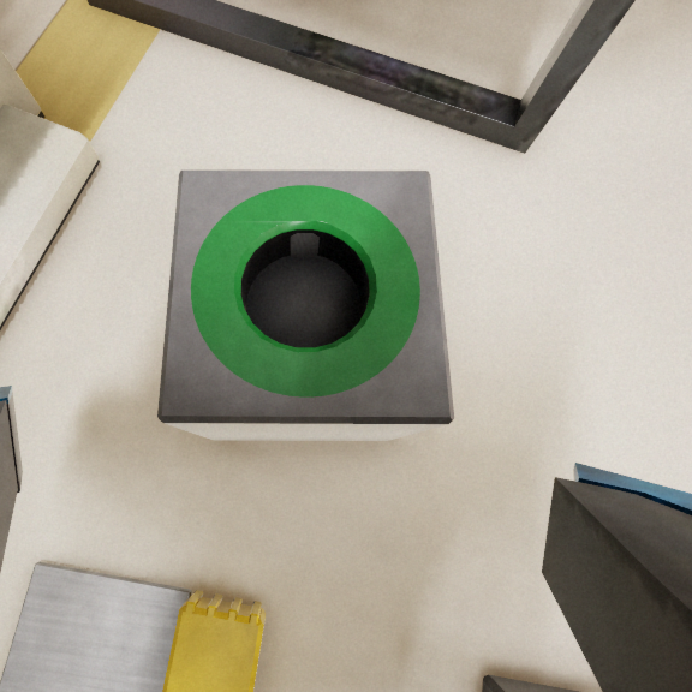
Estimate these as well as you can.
The physical width of the cube comes out to 6.9 centimeters.
